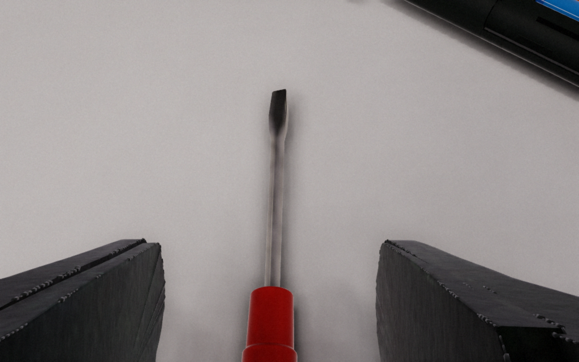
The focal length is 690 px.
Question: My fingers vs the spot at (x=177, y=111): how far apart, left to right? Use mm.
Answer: Left 24 millimetres

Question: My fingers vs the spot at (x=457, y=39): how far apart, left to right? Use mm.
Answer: Right 46 millimetres

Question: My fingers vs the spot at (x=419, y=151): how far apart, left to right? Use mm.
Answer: Right 32 millimetres

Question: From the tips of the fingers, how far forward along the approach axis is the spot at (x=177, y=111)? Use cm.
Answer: 6.4 centimetres

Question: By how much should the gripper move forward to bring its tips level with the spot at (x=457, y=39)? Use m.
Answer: 0.085 metres

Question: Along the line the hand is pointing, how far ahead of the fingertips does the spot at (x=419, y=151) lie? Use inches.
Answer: 2.0 inches

